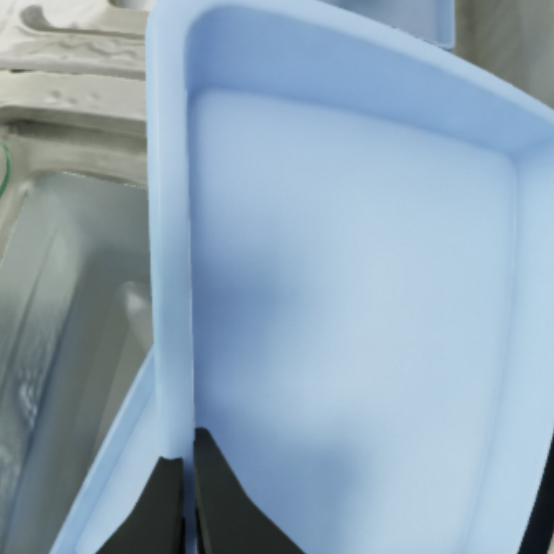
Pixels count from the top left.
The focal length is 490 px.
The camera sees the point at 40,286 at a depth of 13.2 inches.
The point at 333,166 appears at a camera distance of 5.7 inches.
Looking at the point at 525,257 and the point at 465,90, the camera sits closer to the point at 465,90.
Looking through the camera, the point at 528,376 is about 8.4 inches away.
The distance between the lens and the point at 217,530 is 2.4 inches.
